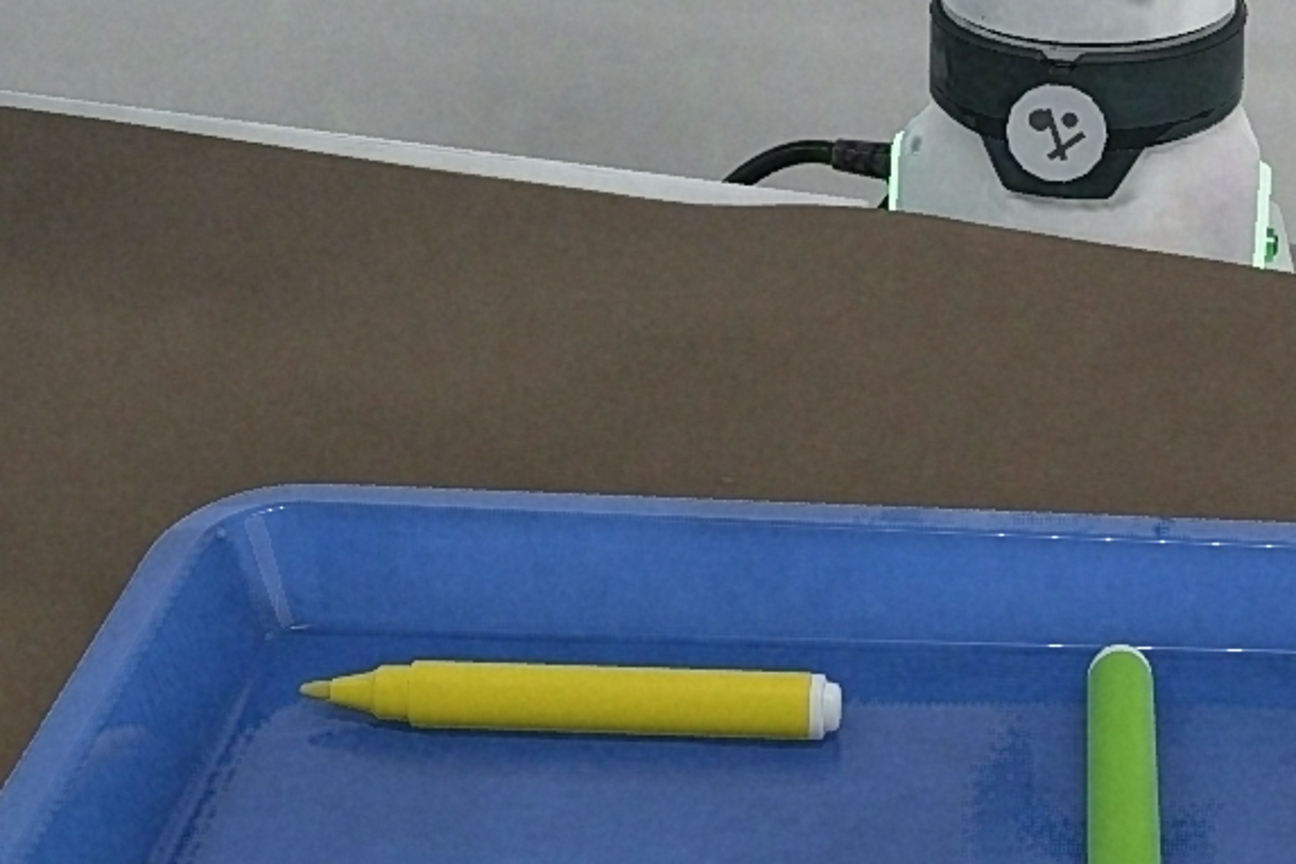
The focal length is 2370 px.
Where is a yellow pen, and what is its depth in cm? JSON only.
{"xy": [401, 686], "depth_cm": 55.2}
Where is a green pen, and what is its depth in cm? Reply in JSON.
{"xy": [1109, 733], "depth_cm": 53.1}
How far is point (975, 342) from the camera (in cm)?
73.1
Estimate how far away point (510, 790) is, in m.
0.538
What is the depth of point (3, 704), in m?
0.571
